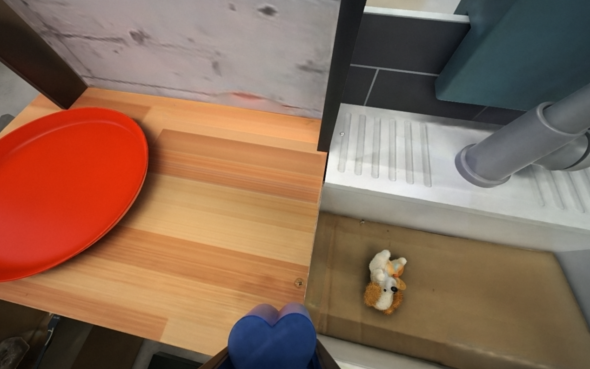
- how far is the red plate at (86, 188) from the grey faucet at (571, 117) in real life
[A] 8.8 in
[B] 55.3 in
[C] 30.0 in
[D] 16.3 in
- D
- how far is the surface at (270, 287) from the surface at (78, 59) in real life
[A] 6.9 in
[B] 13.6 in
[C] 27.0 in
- B
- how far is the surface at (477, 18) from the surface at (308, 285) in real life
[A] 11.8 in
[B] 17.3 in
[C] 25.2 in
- A
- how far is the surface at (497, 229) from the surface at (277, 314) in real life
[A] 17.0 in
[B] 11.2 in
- B
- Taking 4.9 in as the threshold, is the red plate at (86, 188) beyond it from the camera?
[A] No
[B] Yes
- B
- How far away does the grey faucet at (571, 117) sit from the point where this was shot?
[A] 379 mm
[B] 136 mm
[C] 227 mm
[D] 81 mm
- B
